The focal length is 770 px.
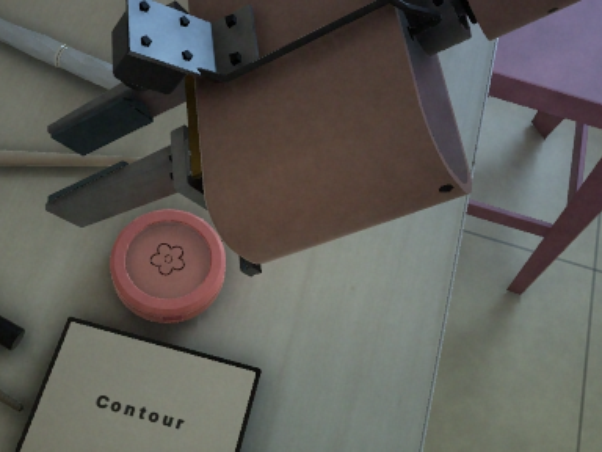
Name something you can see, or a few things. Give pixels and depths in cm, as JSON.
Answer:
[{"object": "pale mascara tube", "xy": [87, 66], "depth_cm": 43.6}, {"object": "pink round blush case", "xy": [168, 270], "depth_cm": 38.6}]

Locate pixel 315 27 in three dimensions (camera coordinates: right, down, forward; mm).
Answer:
(5, -69, 265)

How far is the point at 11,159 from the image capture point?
16.24 inches

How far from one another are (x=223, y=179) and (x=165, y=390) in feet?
0.47

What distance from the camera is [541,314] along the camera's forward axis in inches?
49.85

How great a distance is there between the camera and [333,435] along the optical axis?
0.38 meters

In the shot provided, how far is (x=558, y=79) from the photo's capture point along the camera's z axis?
860 millimetres

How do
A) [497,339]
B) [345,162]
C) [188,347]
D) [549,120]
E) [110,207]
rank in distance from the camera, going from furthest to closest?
1. [549,120]
2. [497,339]
3. [188,347]
4. [110,207]
5. [345,162]

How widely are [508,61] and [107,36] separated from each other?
53.4cm

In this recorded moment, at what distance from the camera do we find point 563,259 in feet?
4.32

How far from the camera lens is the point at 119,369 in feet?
1.20

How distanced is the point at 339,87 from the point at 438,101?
0.04 metres

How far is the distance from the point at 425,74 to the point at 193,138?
88mm

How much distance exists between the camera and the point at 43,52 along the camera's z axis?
43.9cm

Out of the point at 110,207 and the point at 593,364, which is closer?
the point at 110,207

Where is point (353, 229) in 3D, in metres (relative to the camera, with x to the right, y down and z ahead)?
(0.018, 0.001, 0.264)

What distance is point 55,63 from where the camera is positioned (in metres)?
0.44
